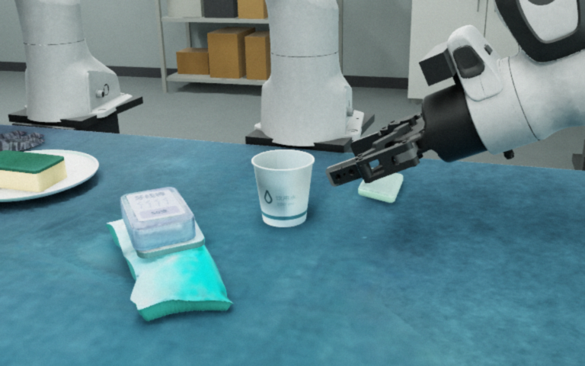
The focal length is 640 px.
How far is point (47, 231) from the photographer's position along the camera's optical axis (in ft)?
2.497

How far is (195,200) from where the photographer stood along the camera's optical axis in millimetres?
841

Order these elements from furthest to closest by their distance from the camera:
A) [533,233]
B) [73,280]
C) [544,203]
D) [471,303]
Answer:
[544,203] > [533,233] > [73,280] > [471,303]

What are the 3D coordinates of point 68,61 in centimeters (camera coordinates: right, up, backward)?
(-41.1, 22.4, -118.1)

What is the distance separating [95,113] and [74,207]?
429 millimetres

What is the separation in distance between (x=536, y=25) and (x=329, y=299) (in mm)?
309

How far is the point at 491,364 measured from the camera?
0.510m

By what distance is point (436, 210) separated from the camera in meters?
0.798

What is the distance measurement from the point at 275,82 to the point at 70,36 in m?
0.417

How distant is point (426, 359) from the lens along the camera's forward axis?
0.518 meters

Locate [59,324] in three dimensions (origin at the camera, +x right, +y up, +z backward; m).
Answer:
(-0.209, -0.127, -0.575)

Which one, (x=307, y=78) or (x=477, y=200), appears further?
(x=307, y=78)

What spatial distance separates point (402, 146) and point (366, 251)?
134 mm

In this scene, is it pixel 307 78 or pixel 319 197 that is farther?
pixel 307 78

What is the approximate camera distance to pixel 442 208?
0.802m

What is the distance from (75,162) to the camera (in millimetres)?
963

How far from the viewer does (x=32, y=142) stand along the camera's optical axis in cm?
107.4
